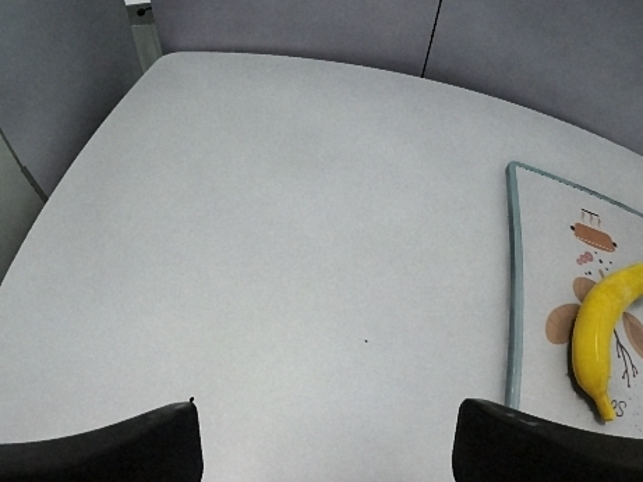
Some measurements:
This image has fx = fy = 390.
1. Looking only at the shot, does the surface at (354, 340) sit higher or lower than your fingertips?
The surface at (354, 340) is higher in the shot.
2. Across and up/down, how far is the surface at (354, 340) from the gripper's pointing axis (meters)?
It's 0.024 meters right and 0.021 meters down in the gripper's frame.
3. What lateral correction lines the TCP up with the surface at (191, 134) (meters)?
I'd say 0.144 meters left.
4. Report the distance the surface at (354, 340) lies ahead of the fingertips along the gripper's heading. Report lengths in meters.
0.197 meters or so.
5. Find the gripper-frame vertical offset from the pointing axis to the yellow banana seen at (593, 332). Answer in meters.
The gripper should go 0.012 meters down.
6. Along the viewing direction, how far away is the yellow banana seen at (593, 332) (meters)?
It's roughly 0.252 meters from the lens.
